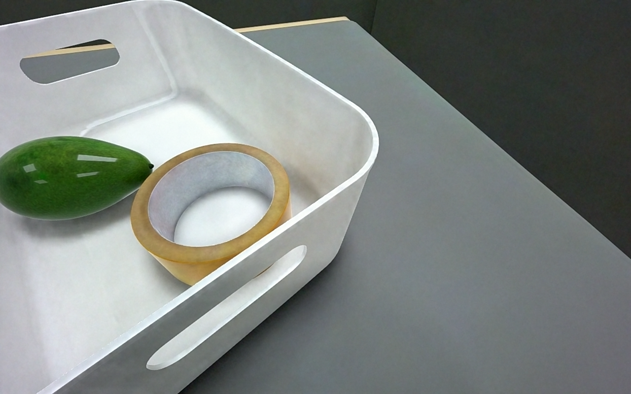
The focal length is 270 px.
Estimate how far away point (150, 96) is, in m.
0.282
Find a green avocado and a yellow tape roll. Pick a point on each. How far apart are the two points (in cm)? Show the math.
Green avocado: pixel (40, 192), depth ≈ 16.1 cm
Yellow tape roll: pixel (165, 186), depth ≈ 17.7 cm
Difference in the image plane ≈ 6.6 cm
Depth difference = 17.7 - 16.1 = 1.6 cm
Total distance = √(difference in the image plane² + depth difference²) = √(6.6² + 1.6²) = 6.8 cm
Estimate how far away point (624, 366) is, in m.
0.148
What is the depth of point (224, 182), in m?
0.214
